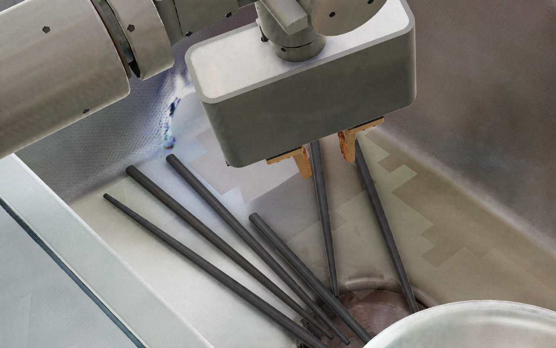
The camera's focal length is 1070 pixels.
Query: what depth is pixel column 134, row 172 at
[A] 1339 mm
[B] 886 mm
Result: B
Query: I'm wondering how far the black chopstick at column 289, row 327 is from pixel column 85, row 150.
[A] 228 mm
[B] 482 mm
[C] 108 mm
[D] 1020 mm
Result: A
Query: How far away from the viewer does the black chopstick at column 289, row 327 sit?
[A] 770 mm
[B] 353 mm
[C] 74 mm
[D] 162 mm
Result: A
